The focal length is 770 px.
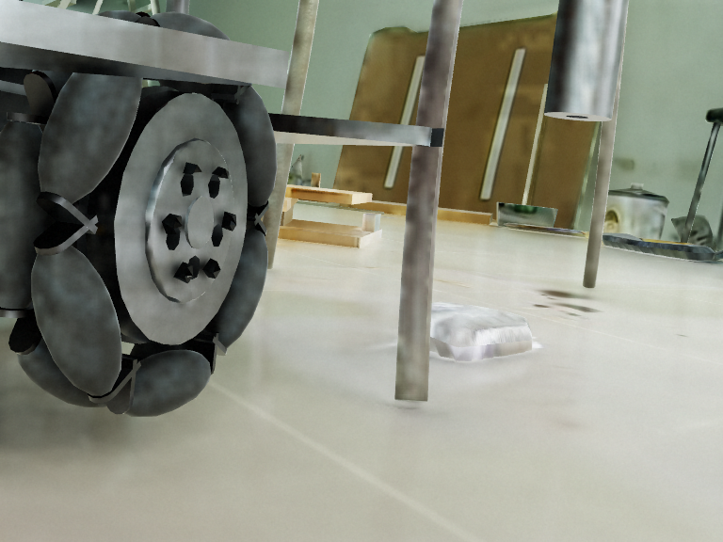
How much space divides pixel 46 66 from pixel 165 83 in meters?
0.116

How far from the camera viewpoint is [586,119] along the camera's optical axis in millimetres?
238

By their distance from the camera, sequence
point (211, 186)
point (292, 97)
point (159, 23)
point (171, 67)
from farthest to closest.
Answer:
point (292, 97) > point (211, 186) > point (159, 23) > point (171, 67)

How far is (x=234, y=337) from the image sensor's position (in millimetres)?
319

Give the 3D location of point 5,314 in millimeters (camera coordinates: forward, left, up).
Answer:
(223, 104, -13)

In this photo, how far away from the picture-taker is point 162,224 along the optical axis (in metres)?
0.252

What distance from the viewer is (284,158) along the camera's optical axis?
81.9 cm

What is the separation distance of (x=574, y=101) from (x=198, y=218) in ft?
0.436

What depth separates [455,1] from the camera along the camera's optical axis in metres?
0.425

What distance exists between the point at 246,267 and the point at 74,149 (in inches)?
4.75

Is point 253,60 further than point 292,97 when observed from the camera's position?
No

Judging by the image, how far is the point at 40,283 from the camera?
0.213m

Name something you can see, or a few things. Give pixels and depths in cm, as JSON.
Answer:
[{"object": "silvery wrapper", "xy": [478, 333], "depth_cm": 50.5}, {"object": "light brown wooden board", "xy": [290, 229], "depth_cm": 127.5}]

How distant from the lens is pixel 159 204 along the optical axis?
249mm

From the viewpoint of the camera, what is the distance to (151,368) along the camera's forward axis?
267 mm

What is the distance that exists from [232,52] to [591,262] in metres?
0.906

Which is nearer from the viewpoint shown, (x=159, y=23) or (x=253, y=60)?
(x=253, y=60)

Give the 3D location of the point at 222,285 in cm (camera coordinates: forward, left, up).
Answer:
(30.5, 5.5, -0.6)
